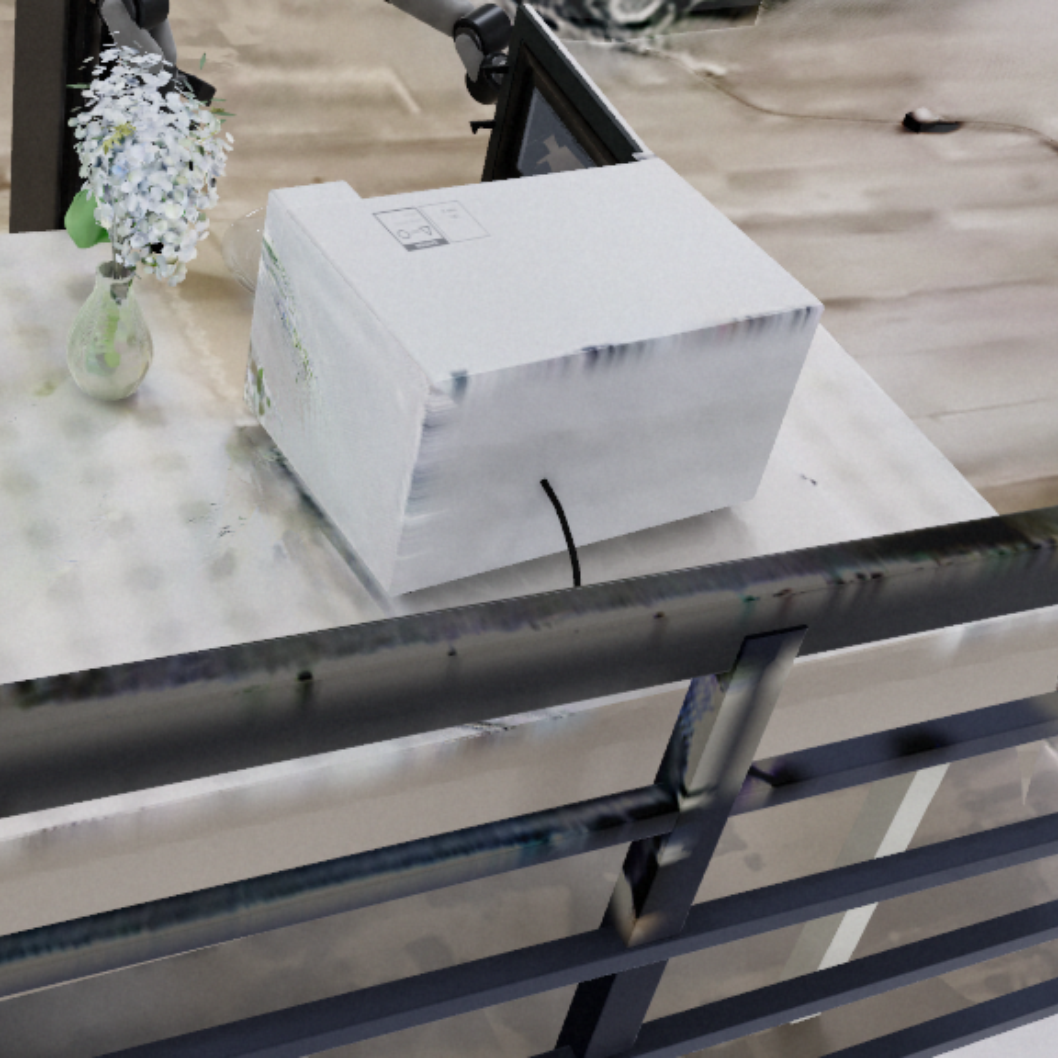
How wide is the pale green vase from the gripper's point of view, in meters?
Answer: 0.08 meters
